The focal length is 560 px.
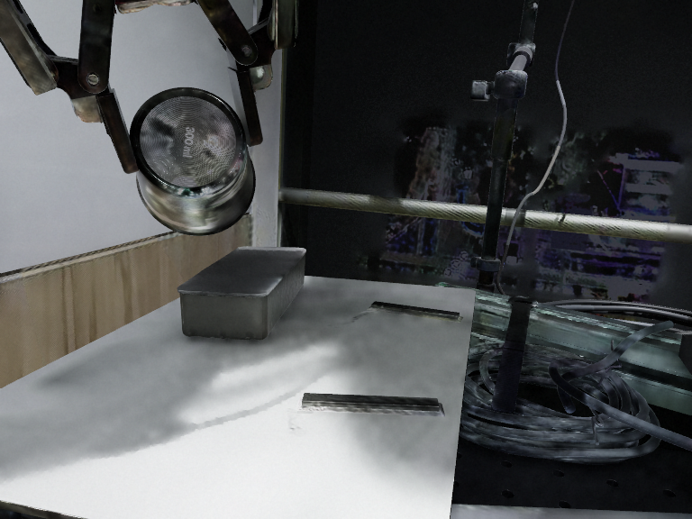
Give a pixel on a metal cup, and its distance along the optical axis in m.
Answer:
[204, 146], 0.281 m

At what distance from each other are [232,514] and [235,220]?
207mm

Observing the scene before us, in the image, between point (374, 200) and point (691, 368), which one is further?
point (374, 200)

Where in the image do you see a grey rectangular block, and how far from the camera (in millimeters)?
[235, 299], 304 millimeters

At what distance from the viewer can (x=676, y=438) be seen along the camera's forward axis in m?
0.253

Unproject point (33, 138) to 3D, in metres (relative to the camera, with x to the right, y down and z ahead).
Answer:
(-0.343, -0.133, 0.613)

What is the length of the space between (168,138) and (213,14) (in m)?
0.064

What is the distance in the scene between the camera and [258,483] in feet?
0.605

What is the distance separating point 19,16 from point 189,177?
0.309ft

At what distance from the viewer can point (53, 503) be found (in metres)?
0.173

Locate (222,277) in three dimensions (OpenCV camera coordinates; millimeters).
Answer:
(-74, 11, 332)

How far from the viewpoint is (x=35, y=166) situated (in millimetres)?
620

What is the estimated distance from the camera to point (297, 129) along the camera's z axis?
1.363m

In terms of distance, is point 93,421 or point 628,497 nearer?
point 93,421

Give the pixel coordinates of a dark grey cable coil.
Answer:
(607,431)

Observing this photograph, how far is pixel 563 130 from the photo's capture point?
24.53 inches

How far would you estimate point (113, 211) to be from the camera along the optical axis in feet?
2.454

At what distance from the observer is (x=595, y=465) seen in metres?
0.290

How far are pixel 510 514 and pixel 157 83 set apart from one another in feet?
2.534

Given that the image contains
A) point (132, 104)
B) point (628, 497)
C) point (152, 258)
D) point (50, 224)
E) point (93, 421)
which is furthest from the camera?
point (152, 258)
